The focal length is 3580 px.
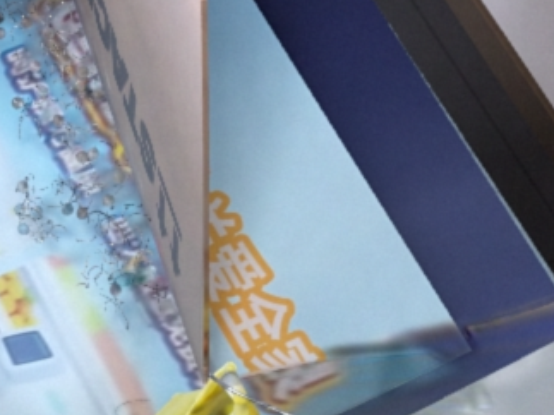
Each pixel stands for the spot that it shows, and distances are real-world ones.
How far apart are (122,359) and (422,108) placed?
423 millimetres

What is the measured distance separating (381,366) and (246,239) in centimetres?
19.6

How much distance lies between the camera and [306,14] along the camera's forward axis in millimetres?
3732

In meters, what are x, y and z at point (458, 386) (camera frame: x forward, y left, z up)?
(3.511, -0.178, -0.176)

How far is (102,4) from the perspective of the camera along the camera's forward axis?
354.7 cm

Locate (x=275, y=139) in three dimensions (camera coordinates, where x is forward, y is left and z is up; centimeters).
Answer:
(365.1, 0.2, 6.9)

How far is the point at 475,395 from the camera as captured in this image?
3273 mm

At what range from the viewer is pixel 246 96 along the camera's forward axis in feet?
12.06

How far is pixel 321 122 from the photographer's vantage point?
3.66 meters

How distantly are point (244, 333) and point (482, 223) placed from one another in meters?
0.27

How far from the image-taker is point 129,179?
3.62 metres

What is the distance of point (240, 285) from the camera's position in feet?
11.69

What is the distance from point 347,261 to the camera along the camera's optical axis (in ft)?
11.74

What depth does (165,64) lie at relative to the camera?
325.6 cm

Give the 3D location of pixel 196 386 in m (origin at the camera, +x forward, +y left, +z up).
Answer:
(3.502, 0.079, -0.175)
